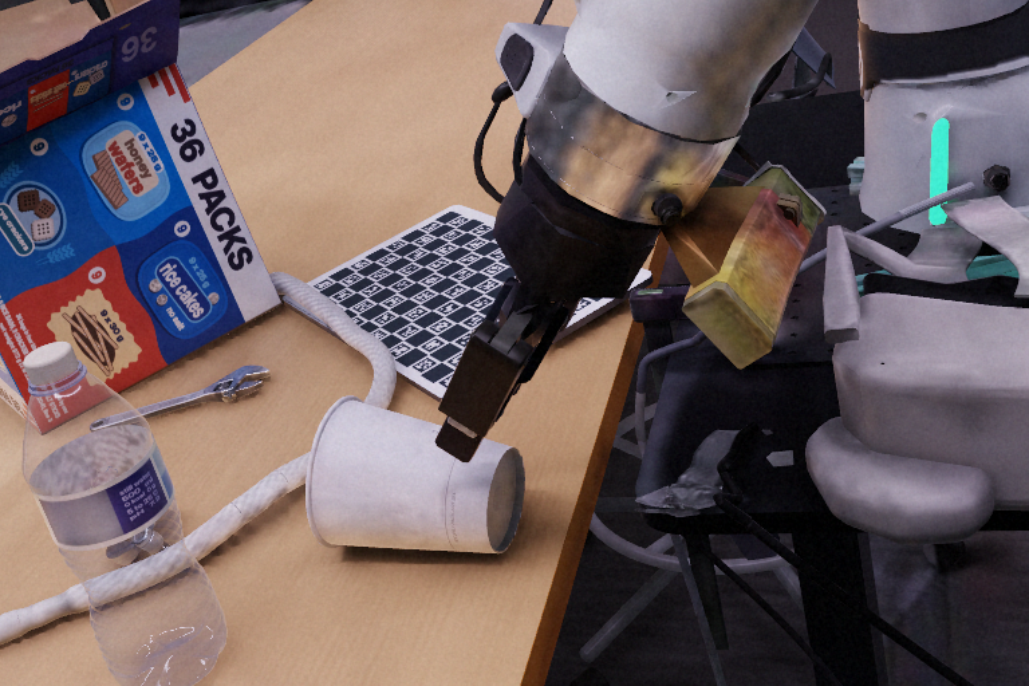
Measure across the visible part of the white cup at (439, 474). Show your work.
Real size: about 12.8 cm
Opposite edges: (307, 470), (525, 477)
Apparent size = sqrt((525 - 307)^2 + (477 - 470)^2) = 218 px
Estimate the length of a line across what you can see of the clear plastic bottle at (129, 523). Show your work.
Real size: about 6.3 cm
Opposite edges: (60, 554), (176, 503)
Apparent size = sqrt((176 - 60)^2 + (554 - 503)^2) = 127 px
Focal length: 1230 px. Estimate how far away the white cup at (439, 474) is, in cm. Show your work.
Distance = focal length * real size / apparent size = 1230 * 12.8 / 218 = 72.2 cm
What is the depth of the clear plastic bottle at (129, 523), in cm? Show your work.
Distance = focal length * real size / apparent size = 1230 * 6.3 / 127 = 61.0 cm
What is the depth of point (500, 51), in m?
0.61
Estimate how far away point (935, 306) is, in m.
0.69
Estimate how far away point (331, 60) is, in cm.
201.1
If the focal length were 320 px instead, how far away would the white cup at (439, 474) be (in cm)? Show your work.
Distance = focal length * real size / apparent size = 320 * 12.8 / 218 = 18.8 cm
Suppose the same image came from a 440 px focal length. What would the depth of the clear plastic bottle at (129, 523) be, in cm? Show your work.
Distance = focal length * real size / apparent size = 440 * 6.3 / 127 = 21.8 cm
